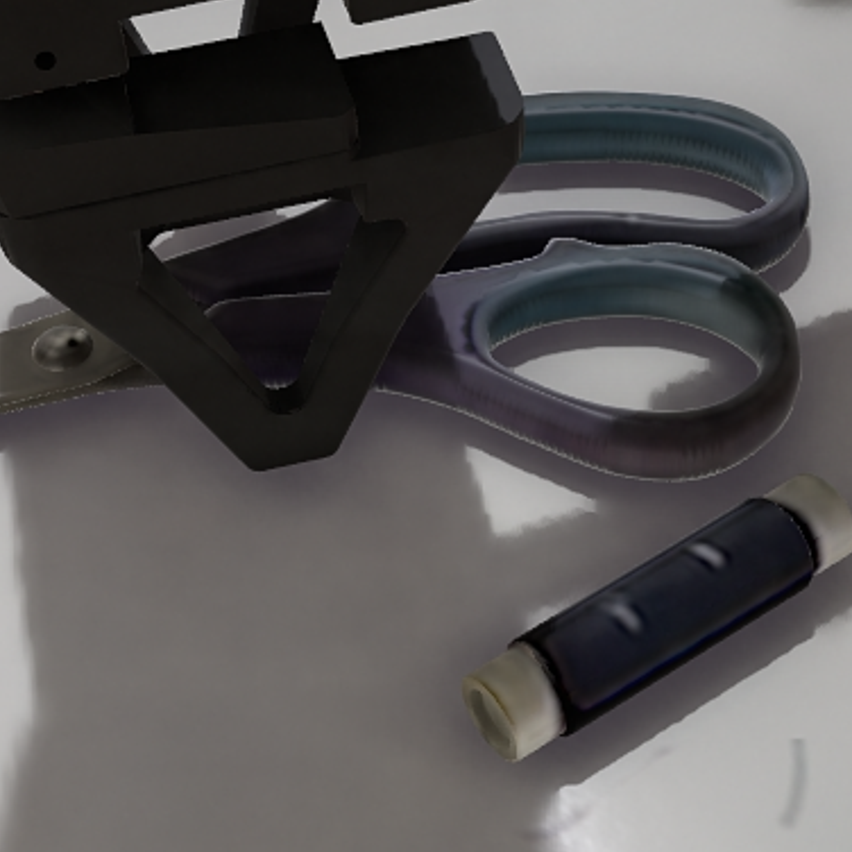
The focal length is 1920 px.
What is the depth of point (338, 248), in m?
0.322
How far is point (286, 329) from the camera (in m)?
0.311
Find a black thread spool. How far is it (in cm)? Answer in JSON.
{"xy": [678, 628], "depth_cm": 26.5}
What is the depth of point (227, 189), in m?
0.234
